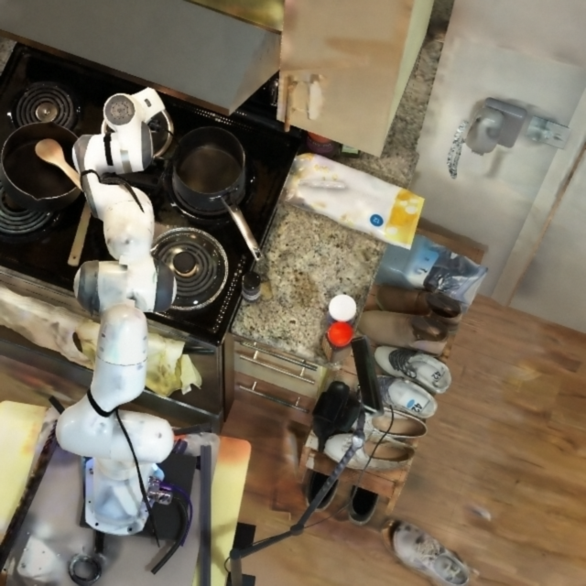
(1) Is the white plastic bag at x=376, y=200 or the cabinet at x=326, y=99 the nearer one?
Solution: Between the white plastic bag at x=376, y=200 and the cabinet at x=326, y=99, the lens is nearest to the cabinet.
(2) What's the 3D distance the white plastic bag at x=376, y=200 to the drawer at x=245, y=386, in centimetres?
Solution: A straight line from the white plastic bag at x=376, y=200 to the drawer at x=245, y=386 would be 71 centimetres long.
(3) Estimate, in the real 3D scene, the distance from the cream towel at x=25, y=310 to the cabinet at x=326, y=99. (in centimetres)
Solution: The distance separating the cream towel at x=25, y=310 and the cabinet at x=326, y=99 is roughly 106 centimetres.
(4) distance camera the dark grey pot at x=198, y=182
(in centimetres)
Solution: The estimated depth of the dark grey pot at x=198, y=182 from the camera is 405 centimetres.
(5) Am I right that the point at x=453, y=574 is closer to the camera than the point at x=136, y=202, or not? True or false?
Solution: False
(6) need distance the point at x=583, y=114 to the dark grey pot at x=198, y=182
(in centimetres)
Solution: The point at x=583, y=114 and the dark grey pot at x=198, y=182 are 96 centimetres apart.
